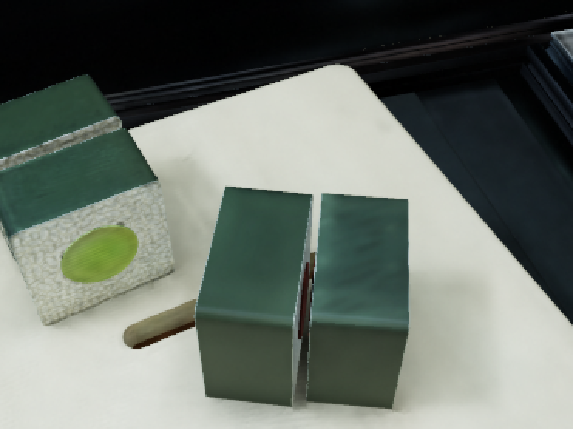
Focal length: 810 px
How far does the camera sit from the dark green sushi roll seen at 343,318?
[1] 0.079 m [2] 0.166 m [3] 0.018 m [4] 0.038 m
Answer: 2
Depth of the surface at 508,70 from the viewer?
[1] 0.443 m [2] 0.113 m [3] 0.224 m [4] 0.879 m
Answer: 1
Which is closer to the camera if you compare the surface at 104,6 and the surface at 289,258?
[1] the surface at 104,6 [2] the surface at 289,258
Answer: 2
